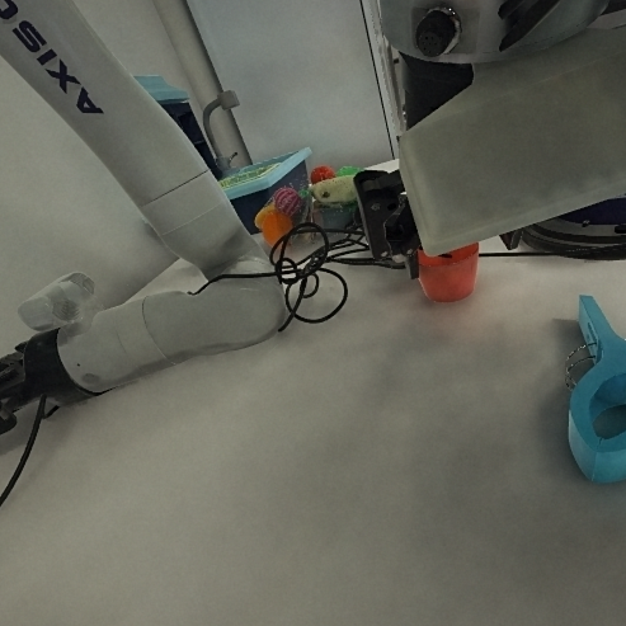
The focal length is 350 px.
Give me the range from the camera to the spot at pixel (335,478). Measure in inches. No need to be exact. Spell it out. Eight inches
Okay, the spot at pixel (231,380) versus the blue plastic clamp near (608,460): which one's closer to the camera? The blue plastic clamp near (608,460)
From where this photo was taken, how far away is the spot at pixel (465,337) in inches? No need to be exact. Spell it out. Ten inches
